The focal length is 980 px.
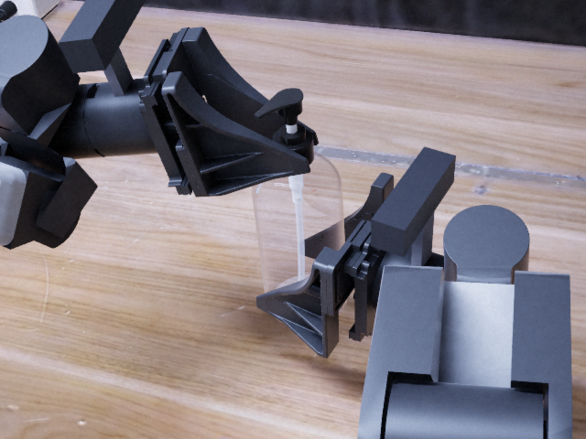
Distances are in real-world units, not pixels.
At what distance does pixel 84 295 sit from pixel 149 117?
310 millimetres

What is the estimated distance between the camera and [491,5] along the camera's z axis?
3.935ft

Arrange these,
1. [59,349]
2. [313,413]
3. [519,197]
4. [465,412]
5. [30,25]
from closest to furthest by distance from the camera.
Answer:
[465,412]
[30,25]
[313,413]
[59,349]
[519,197]

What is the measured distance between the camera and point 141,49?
4.224ft

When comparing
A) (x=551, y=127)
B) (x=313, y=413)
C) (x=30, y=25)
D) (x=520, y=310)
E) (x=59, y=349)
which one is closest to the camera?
(x=520, y=310)

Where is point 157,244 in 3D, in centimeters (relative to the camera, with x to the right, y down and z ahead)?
(-13.6, 2.5, 98.6)

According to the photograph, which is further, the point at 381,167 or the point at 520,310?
the point at 381,167

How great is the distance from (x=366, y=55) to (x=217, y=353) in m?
0.501

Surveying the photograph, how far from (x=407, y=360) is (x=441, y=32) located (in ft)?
2.855

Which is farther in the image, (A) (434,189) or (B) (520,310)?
(A) (434,189)

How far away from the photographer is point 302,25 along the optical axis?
50.75 inches

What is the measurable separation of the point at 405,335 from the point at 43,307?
0.564 m

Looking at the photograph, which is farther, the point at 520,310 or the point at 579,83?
the point at 579,83

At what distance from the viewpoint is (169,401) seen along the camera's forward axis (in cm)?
83.0

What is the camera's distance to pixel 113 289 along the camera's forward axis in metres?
0.944

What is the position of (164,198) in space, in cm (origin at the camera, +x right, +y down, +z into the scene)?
(-13.7, -2.2, 104.2)

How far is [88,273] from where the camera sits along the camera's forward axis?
965mm

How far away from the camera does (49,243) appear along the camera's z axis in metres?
0.722

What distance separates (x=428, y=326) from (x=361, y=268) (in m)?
0.261

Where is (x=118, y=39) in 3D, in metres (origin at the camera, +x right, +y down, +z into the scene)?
(-0.120, -0.124, 0.673)

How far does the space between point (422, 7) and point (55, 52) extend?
0.658m

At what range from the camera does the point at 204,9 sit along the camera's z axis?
1347 mm

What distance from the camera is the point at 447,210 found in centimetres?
97.6
